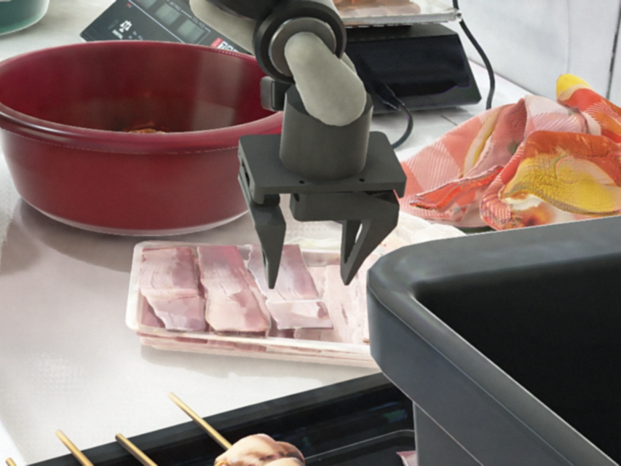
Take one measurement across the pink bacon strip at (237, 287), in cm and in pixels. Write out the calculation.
True span ≈ 4.1 cm
Edges: (205, 291), (258, 286)
Span in the image = √((258 − 205)² + (291 − 286)²) = 53 px
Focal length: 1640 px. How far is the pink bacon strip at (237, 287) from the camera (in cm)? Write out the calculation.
Distance from the camera = focal length × true span / span in the image = 1640 × 4.1 / 53 = 126.9 cm
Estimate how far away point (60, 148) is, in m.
1.305
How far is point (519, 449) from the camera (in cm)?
53.9
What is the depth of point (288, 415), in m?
1.035
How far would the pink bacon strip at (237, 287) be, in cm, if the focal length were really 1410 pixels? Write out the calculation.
Distance from the camera = focal length × true span / span in the image = 1410 × 4.1 / 53 = 109.1 cm
